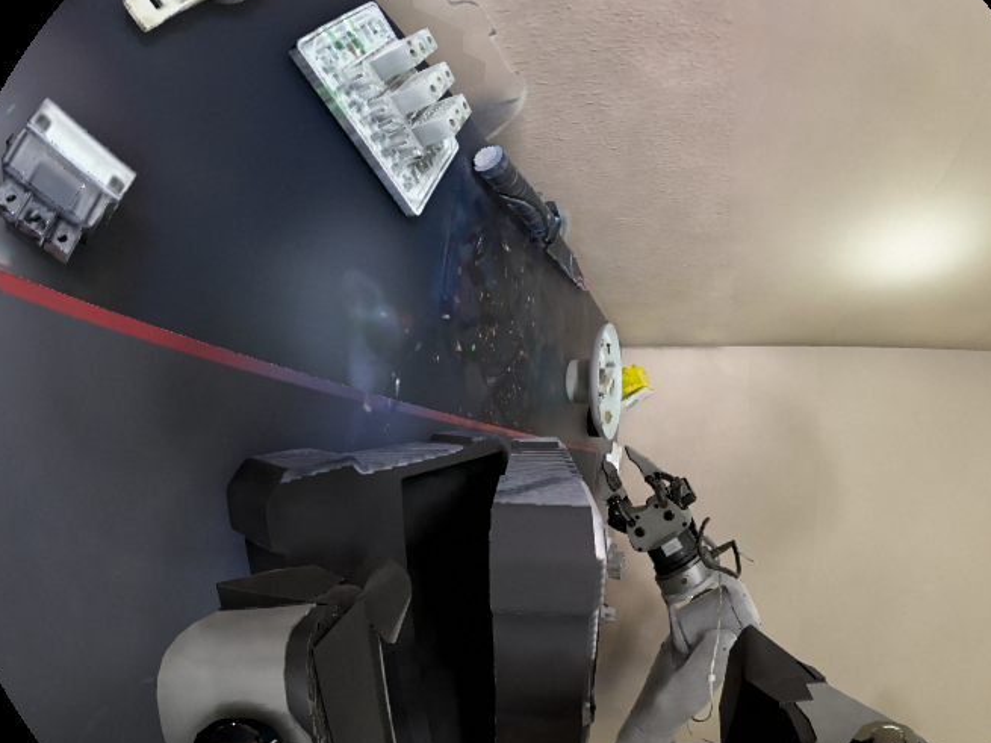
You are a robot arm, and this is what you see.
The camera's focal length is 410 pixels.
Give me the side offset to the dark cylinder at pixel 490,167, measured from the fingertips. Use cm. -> left by 3.3 cm
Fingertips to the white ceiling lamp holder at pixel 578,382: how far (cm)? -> roughly 41.3 cm
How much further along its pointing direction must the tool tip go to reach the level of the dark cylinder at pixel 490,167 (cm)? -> roughly 17.6 cm
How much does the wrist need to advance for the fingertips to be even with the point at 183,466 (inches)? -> roughly 1.1 in
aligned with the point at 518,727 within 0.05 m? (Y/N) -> Y
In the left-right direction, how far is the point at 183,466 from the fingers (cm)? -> left by 12.3 cm
